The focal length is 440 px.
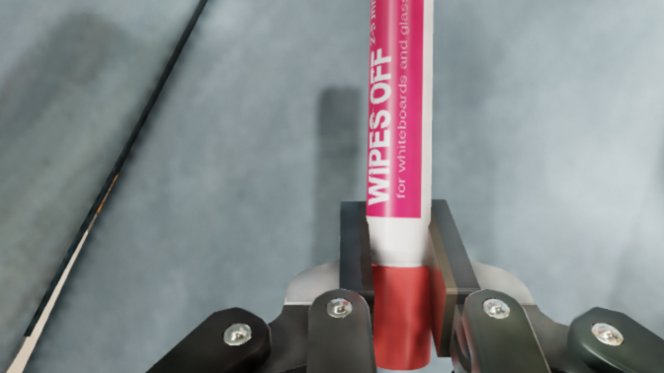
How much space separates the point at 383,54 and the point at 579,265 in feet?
0.445

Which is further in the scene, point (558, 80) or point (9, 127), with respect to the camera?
point (558, 80)

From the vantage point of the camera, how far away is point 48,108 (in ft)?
0.474

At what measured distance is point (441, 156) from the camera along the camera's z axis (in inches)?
7.13

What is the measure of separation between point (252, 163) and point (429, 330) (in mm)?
105

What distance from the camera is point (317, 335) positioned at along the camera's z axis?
0.080 meters

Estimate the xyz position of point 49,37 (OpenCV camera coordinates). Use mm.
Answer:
(-85, -45, 133)

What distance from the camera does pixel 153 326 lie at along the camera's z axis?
0.189 metres

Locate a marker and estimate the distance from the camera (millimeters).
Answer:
[402, 39], 109 millimeters

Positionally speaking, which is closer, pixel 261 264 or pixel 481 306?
pixel 481 306

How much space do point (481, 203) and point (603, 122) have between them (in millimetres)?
61

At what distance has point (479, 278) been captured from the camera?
99 millimetres

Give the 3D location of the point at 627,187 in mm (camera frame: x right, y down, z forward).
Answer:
(125, 1, 181)

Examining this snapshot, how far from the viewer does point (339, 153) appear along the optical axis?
0.182m

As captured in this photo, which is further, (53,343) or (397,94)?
(53,343)

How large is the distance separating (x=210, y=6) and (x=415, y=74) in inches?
4.69

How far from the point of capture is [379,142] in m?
0.111

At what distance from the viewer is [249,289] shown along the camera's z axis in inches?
7.31
